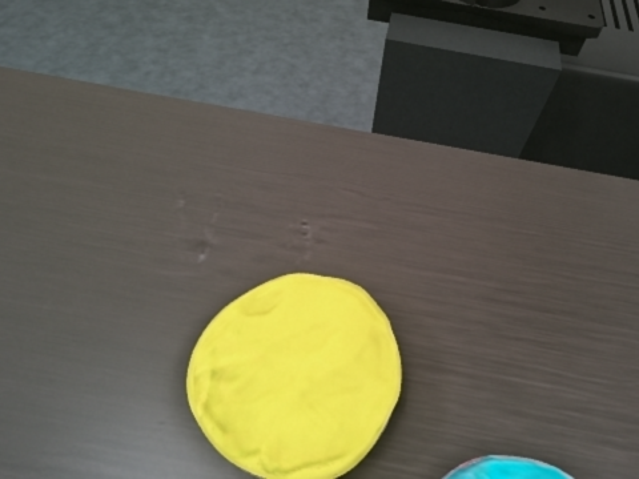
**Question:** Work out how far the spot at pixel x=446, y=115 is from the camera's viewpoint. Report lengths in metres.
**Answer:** About 0.44 meters

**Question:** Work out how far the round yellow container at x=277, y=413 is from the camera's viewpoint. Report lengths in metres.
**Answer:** About 0.21 meters

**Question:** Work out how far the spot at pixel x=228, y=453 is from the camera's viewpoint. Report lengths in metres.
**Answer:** About 0.20 meters

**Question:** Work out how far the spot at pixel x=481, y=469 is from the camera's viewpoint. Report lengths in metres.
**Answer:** About 0.19 meters

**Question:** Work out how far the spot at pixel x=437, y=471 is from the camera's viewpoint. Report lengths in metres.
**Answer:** About 0.21 meters

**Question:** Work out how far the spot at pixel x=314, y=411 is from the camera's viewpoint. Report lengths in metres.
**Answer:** About 0.21 meters

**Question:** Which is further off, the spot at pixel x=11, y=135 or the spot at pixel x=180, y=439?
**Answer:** The spot at pixel x=11, y=135

